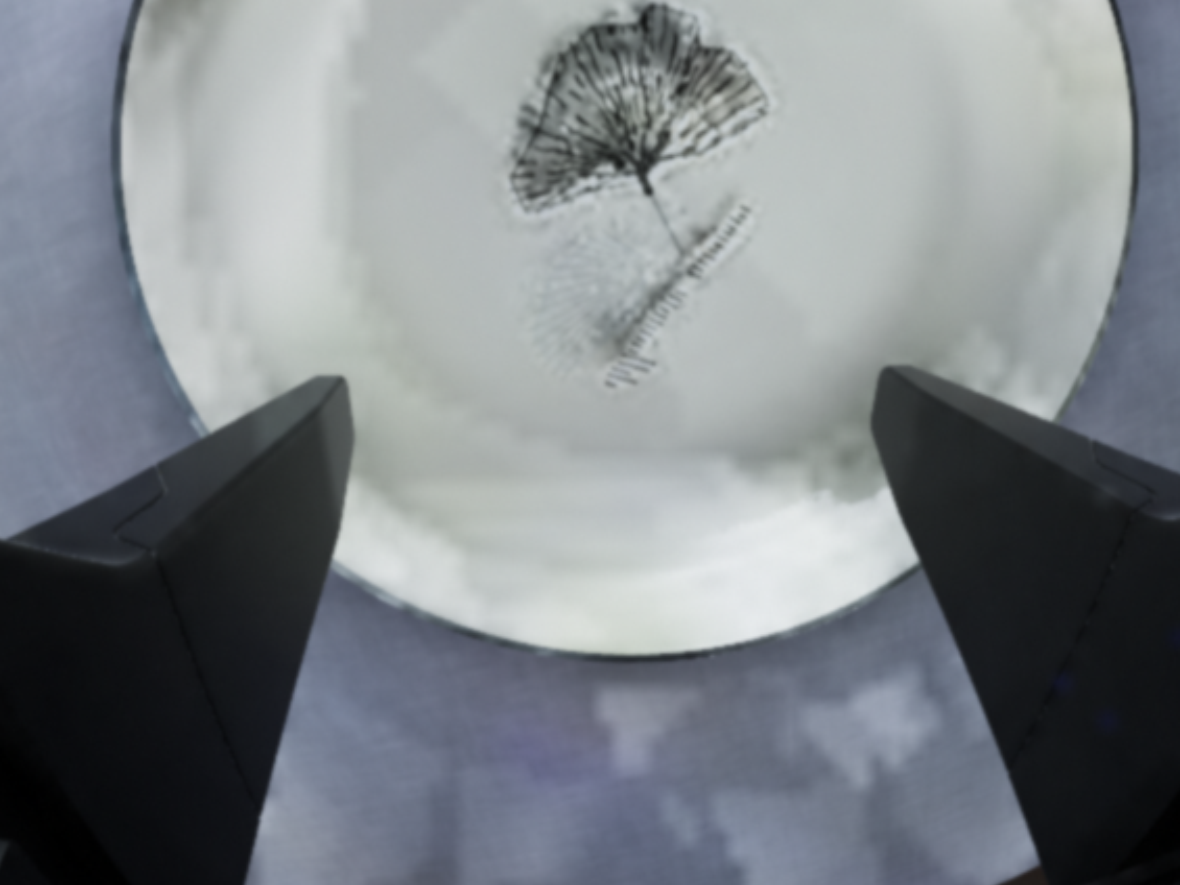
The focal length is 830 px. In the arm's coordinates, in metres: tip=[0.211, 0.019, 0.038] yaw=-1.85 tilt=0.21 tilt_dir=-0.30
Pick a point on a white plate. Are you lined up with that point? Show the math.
White plate: pixel (663, 278)
Where the gripper would land: (597, 342)
Gap right in the picture ≈ 0.012 m
Gap up in the picture ≈ 0.012 m
Picture right, in the arm's axes = (cos(yaw), sin(yaw)) = (cos(-1.85), sin(-1.85)) = (-0.276, -0.961)
Picture up, in the arm's axes = (-sin(yaw), cos(yaw)) = (0.961, -0.276)
Move = gap right × picture right + gap up × picture up = 0.012 × (-0.276, -0.961) + 0.012 × (0.961, -0.276) = (0.008, -0.015) m
Target = tip + move = (0.211, 0.019) + (0.008, -0.015) = (0.219, 0.004) m
Length of the move = √(0.008² + (-0.015)²) = 0.017 m
Lined up (within 0.02 m)? 0.017 < 0.02, so yes
